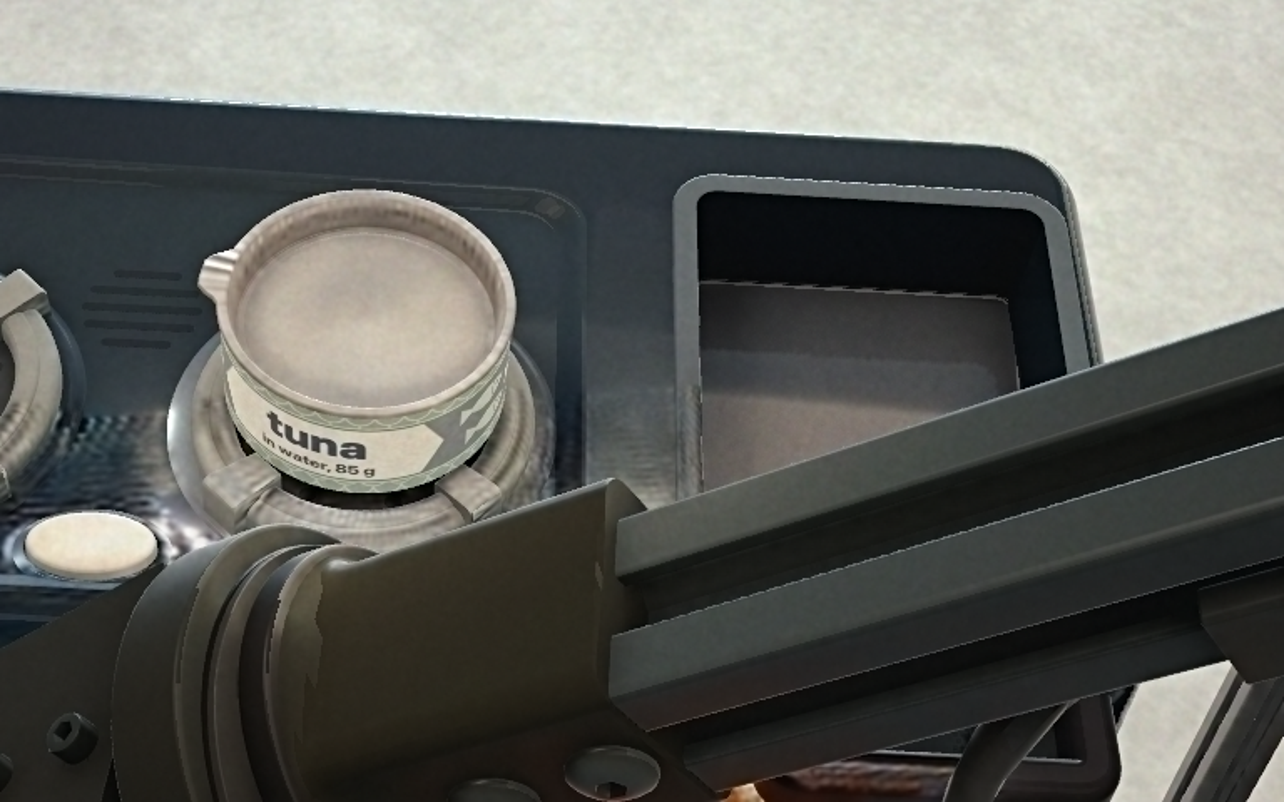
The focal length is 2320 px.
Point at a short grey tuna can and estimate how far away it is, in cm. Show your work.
Location: (371, 343)
Edge pixels: (332, 192), (405, 489)
Apparent span = sqrt((405 - 332)**2 + (489 - 192)**2) = 306 px
Actual span ~ 7.2 cm
Distance from the camera = focal length * actual span / apparent span = 2320 * 7.2 / 306 = 54.6 cm
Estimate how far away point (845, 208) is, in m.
0.61
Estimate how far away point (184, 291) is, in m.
0.57
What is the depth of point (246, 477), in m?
0.52
